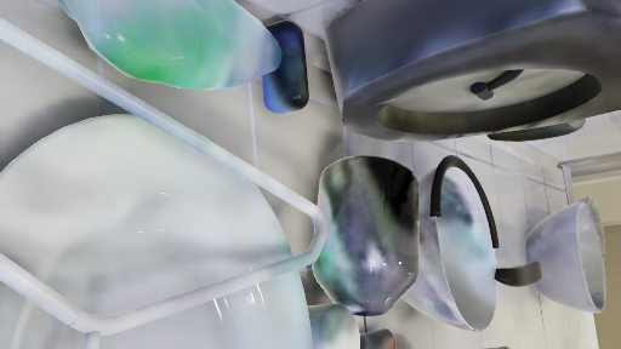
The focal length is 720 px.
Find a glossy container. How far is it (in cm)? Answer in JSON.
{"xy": [363, 235], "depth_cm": 40.1}
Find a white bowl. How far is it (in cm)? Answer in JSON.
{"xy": [571, 282], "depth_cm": 78.3}
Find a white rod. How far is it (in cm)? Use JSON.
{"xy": [17, 273], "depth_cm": 22.4}
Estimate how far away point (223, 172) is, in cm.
33.9
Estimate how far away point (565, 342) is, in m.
0.92
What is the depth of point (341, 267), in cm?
40.1
